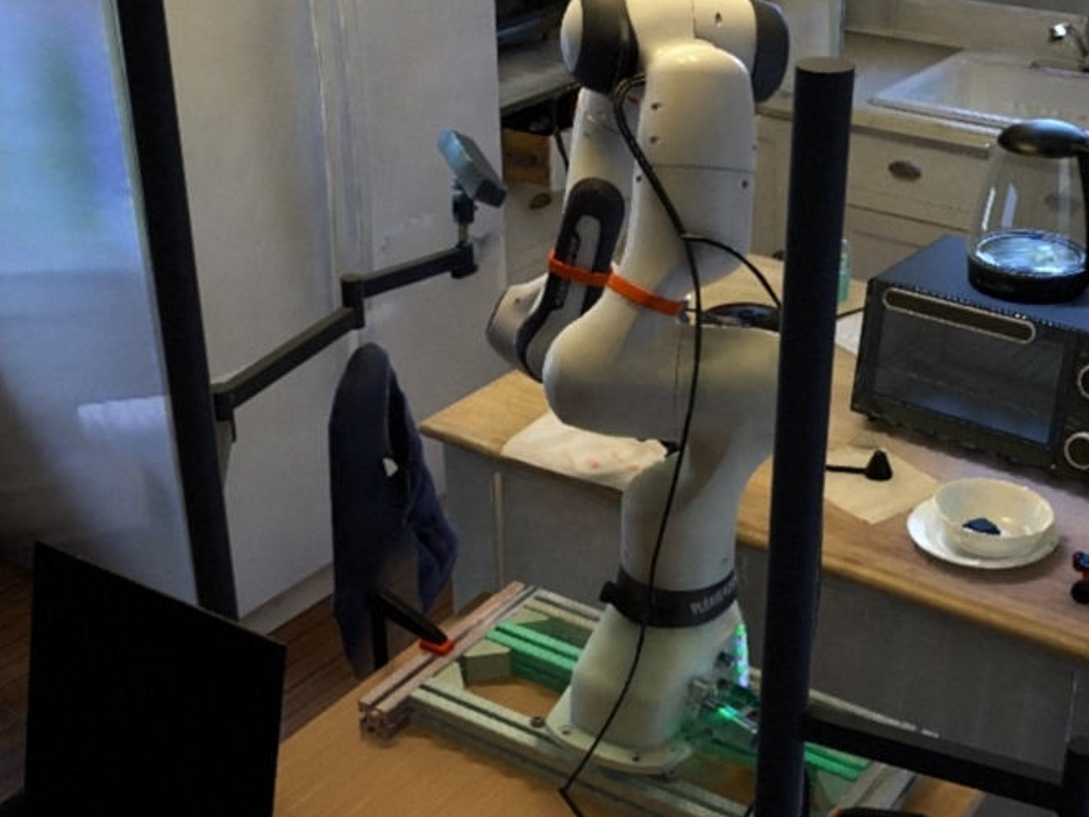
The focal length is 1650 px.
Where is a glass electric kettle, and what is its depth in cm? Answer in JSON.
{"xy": [1022, 260], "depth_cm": 200.8}
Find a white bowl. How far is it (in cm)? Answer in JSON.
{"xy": [1027, 507], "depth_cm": 194.8}
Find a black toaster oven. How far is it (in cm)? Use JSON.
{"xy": [1027, 368], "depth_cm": 202.0}
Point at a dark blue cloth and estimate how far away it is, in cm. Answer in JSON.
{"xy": [371, 450], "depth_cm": 183.4}
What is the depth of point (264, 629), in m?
3.35
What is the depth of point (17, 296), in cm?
314.4
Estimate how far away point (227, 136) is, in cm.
289.3
